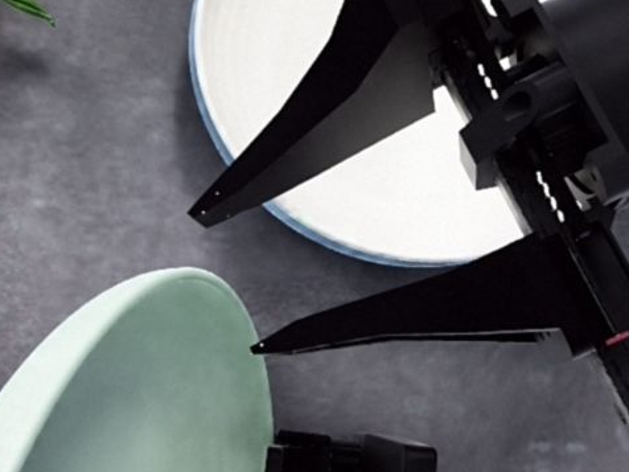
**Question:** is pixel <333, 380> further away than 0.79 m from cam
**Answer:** No.

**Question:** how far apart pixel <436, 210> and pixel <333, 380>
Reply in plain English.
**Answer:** 0.088 m

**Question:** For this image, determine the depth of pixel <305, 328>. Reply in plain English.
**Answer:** Estimated at 0.188 m.

